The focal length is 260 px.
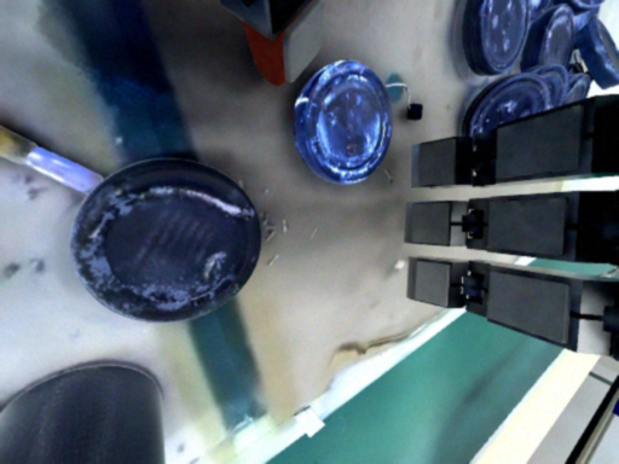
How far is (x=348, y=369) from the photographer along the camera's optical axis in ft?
0.728

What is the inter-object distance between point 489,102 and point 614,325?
6.48 inches

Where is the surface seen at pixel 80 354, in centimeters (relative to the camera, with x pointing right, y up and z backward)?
(-10.4, -5.6, -11.7)

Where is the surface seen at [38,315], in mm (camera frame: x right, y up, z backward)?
(-112, -35, -106)

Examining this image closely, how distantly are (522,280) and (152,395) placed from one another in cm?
18.9

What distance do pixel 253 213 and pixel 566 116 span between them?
0.140 metres

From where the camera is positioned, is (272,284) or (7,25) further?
(272,284)

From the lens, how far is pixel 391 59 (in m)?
0.164

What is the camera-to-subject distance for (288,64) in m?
0.100

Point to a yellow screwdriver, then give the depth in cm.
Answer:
(15, 148), 8.5 cm

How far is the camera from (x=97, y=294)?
0.086m

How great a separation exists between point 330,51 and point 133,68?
97 mm

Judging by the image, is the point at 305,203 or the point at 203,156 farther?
the point at 305,203

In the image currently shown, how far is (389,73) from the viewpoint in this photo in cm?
16.6

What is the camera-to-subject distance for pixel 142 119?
0.107m

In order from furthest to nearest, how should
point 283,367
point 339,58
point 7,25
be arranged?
1. point 283,367
2. point 339,58
3. point 7,25

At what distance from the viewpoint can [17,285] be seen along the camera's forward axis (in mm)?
101

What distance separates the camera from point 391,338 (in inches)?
9.59
